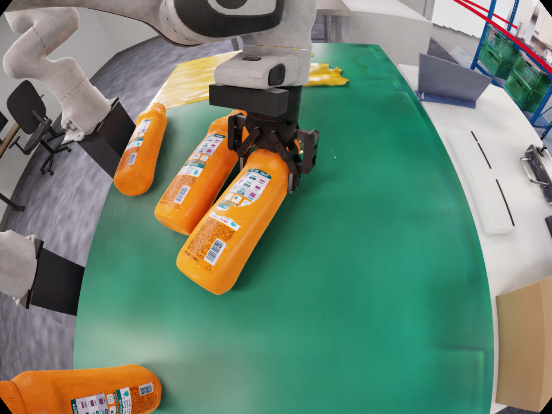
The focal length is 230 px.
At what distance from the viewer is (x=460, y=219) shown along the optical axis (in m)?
0.328

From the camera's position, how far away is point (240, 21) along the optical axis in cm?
16.1

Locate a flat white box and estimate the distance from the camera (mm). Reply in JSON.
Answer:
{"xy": [492, 200], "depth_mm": 320}

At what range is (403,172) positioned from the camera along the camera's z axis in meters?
0.391

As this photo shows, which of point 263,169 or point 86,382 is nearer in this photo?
point 86,382

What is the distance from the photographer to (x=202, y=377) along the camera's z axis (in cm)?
26.7

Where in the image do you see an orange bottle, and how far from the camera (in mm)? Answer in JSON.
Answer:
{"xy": [236, 225], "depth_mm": 296}

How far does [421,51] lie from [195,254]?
5.920 ft

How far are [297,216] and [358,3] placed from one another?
170.6 centimetres

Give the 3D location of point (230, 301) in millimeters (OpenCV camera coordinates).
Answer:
(-69, 142, 322)

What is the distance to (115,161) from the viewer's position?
639 millimetres

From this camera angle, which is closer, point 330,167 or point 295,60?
point 295,60

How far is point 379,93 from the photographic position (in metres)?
0.512

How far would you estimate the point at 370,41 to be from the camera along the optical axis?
115.6cm

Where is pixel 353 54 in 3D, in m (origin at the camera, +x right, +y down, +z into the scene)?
(0.261, -0.513, 0.632)

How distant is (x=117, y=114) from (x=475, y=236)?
977 mm

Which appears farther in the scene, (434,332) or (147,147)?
(147,147)

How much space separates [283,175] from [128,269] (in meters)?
0.335

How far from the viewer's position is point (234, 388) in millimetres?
256

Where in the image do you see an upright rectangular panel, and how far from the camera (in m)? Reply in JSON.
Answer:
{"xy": [456, 88], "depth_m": 0.451}
